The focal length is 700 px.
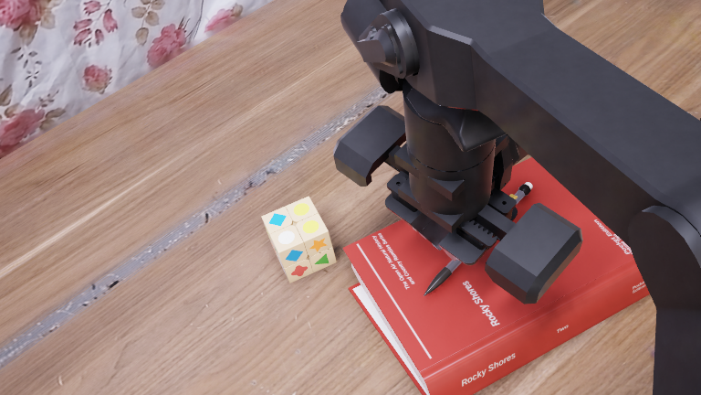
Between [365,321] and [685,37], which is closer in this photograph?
[365,321]

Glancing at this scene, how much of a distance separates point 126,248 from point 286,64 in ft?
1.02

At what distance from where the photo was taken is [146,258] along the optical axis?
709 millimetres

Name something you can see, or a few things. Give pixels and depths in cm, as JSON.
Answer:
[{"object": "puzzle cube", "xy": [304, 250], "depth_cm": 63.7}, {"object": "mechanical pencil", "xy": [453, 265], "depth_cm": 59.3}]

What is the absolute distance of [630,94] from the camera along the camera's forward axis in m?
0.27

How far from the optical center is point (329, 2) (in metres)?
0.96

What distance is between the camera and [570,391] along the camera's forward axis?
1.818 feet

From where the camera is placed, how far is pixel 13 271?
724 millimetres

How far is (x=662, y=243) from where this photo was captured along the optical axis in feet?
0.74

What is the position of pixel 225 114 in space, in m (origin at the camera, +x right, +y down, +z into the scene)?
(-0.148, -0.098, 0.837)

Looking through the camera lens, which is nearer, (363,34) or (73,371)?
(363,34)

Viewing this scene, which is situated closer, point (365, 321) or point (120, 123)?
point (365, 321)

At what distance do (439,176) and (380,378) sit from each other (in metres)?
0.22

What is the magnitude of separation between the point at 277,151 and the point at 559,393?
39.4cm

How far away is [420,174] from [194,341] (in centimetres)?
29.8

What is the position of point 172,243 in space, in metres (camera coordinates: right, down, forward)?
(-0.182, 0.047, 0.716)

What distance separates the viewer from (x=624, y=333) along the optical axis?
1.902 feet

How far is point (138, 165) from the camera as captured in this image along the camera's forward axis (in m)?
0.80
